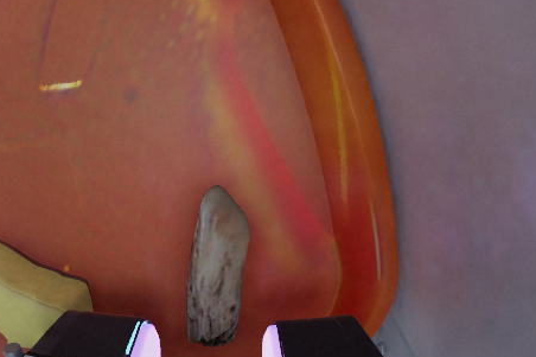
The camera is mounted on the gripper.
* **fingertip distance (pixel (x=12, y=18)):** 157 mm
* **fingertip distance (pixel (x=78, y=23)):** 127 mm
